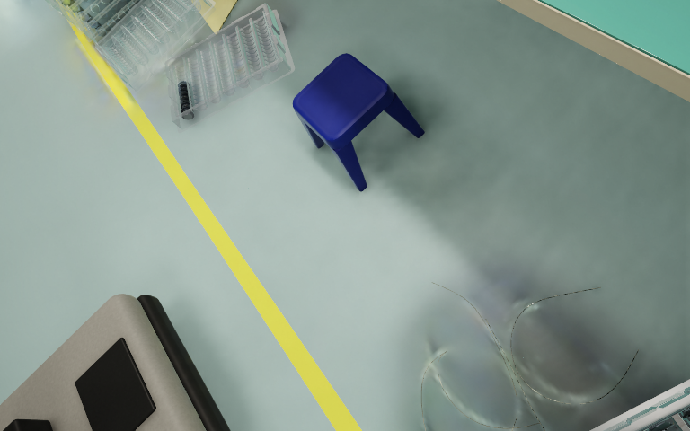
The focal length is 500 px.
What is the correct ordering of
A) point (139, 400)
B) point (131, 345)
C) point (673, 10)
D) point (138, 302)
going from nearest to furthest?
1. point (673, 10)
2. point (139, 400)
3. point (131, 345)
4. point (138, 302)

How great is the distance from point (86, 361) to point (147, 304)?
184 millimetres

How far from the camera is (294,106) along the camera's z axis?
119.7cm

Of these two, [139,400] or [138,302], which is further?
[138,302]

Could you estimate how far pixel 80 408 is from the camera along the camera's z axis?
108.8 centimetres

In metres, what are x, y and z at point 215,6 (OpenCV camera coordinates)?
(-0.473, -0.762, 1.809)

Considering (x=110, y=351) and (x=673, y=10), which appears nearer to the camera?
(x=673, y=10)

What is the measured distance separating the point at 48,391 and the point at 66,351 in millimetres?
93

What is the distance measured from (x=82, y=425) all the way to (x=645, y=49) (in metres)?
1.20

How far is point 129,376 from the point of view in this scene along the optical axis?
1.06 m

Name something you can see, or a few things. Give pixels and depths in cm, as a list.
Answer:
- blue plastic stool (360, 101): 112.6 cm
- clear slotted tray (214, 64): 163.1 cm

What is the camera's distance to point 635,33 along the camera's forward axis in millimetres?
370

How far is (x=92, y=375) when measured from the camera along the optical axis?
1.10 m

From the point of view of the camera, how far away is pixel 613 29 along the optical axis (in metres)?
0.38

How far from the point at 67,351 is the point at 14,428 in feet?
0.62

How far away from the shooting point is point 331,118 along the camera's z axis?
3.736 ft

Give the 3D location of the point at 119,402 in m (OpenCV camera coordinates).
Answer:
(-0.476, 0.395, 1.046)

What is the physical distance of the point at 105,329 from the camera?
1147 millimetres
